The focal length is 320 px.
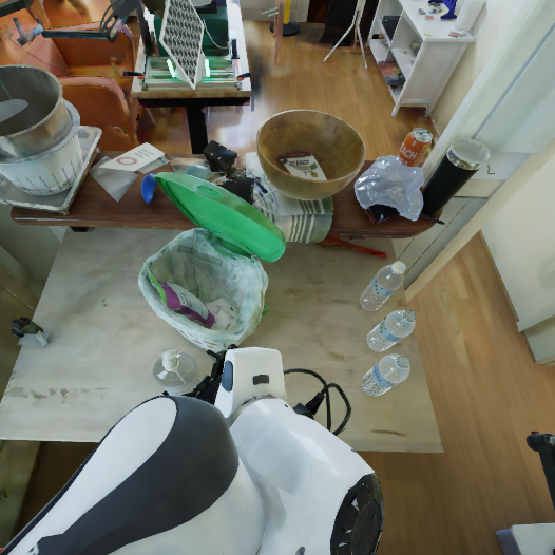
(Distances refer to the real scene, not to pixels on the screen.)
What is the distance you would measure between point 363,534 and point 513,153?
3.250 ft

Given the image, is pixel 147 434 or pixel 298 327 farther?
pixel 298 327

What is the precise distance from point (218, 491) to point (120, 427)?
0.251 ft

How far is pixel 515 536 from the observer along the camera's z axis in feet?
4.38

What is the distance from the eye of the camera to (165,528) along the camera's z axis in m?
0.16

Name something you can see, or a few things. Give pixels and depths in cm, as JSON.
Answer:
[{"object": "large wooden bowl", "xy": [316, 166], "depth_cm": 96.3}, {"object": "steel bowl", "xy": [39, 114], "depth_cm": 80.1}, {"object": "black tumbler", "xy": [434, 203], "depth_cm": 91.4}]

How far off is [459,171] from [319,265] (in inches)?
16.21

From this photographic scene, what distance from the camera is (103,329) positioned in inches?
31.62

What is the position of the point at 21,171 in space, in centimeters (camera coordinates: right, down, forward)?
(-62.1, -24.8, 69.6)

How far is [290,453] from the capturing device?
0.25m

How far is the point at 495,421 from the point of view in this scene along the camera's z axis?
5.671ft

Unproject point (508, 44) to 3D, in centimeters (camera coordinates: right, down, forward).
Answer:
(43.0, -44.9, 70.6)

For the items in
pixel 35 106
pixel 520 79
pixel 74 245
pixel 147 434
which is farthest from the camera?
pixel 74 245

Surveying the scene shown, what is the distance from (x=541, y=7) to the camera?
0.64 meters

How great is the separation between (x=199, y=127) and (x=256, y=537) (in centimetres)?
195.5

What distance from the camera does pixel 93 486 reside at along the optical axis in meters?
0.17

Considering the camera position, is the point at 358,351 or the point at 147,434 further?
the point at 358,351

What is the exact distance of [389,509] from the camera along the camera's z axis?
1.45 meters
